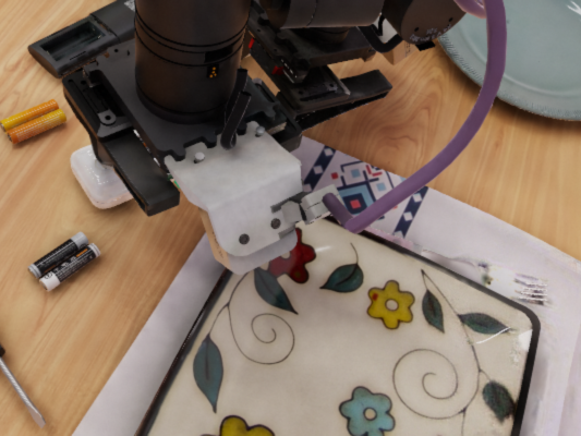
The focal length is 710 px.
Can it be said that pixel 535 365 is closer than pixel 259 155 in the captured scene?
No

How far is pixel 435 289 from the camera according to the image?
0.499m

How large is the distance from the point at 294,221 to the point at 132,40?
6.04 inches

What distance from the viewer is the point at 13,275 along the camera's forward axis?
0.470 m

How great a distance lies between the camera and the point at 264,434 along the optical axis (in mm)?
431

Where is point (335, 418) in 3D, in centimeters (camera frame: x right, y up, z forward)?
(2.8, -12.5, 44.4)

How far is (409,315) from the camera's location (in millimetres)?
492

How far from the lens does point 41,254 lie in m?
0.481

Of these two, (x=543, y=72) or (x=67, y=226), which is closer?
(x=67, y=226)

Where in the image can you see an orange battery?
(29, 113)

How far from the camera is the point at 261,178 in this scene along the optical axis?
0.370 m

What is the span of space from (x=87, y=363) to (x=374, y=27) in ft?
1.021

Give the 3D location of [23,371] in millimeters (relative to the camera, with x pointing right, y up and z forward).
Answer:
(-164, -94, 438)

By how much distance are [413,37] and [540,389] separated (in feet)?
0.842

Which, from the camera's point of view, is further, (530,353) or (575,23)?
(575,23)

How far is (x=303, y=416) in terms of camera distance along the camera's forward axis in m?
0.441

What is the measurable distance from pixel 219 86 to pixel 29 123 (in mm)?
210

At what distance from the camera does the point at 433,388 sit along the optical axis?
1.530ft
